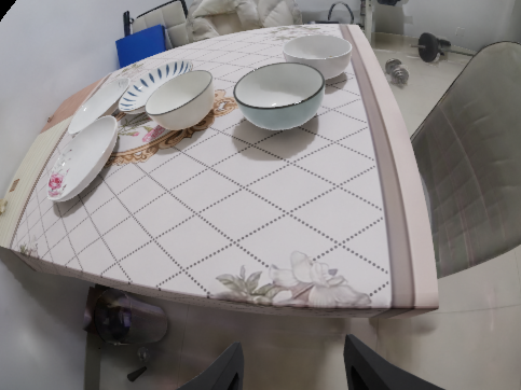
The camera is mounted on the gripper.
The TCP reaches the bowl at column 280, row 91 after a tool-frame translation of 1 cm to the left, 18 cm up and 29 cm forward.
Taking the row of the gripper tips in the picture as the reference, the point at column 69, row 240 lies above it.
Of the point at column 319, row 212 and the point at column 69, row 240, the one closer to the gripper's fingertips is the point at column 319, row 212.
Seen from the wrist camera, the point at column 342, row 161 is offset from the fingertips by 6 cm to the right.
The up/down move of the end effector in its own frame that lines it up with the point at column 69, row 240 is 2 cm down.
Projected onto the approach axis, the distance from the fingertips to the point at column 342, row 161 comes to 20 cm.
